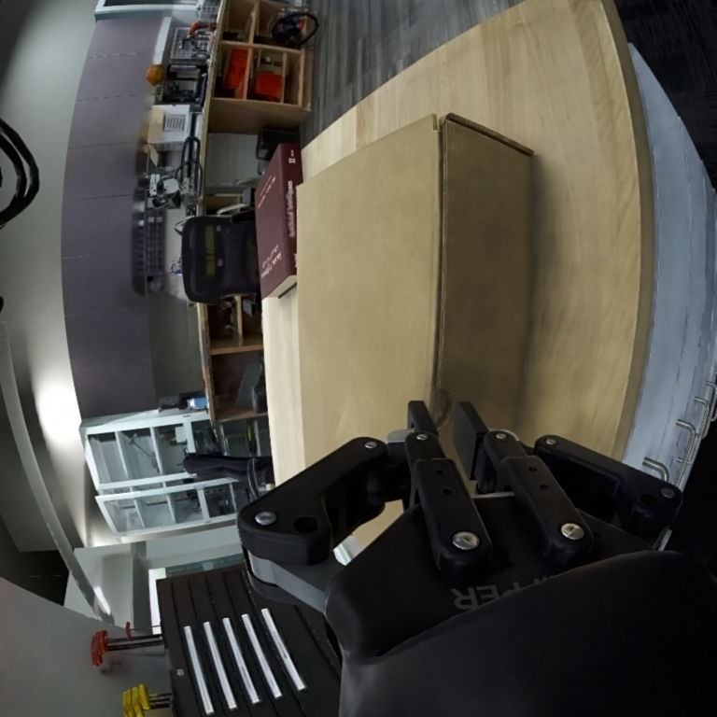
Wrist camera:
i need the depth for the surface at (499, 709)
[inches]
It's about 0.9 in away.
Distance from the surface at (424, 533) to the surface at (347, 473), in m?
About 0.031 m, straight-line.
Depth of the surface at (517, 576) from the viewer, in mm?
It's 62 mm away.
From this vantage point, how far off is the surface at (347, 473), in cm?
10.2 cm, roughly.
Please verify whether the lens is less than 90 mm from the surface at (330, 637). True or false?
true
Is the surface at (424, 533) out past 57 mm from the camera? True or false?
true
